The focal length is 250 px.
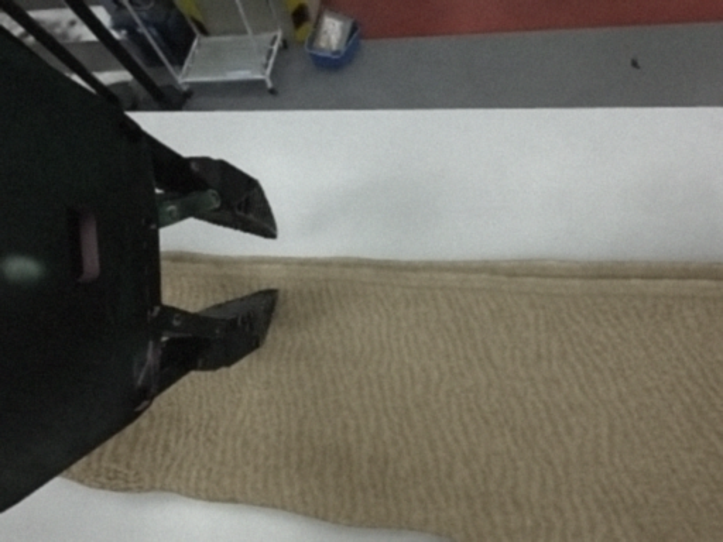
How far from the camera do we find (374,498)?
0.480 feet

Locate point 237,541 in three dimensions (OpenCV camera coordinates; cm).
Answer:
(-7.9, 17.2, 15.7)

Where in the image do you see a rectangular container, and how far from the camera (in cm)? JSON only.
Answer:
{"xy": [345, 40], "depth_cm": 137.7}

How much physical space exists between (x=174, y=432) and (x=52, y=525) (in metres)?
0.104

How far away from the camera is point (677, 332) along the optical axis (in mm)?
160

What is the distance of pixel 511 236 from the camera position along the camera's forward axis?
19.8 cm

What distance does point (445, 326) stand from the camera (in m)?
0.173

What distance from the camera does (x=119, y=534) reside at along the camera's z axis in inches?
6.46

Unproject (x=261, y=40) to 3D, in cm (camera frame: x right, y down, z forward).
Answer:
(-58.4, -135.4, 144.6)

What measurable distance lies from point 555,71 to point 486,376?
1.796 metres

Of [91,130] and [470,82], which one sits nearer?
[91,130]

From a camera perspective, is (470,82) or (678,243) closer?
(678,243)

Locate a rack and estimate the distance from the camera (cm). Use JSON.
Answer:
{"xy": [209, 65], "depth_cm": 142.0}

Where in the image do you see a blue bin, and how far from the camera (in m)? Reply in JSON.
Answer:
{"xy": [329, 62], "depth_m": 1.388}

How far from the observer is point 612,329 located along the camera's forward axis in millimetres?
164

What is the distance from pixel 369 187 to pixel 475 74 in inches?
61.92

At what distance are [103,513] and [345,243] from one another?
25.3cm

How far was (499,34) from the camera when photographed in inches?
54.34

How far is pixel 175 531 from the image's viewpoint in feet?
0.530

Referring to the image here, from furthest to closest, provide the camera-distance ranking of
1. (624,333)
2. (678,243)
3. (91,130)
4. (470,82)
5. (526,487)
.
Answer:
(470,82)
(678,243)
(624,333)
(526,487)
(91,130)
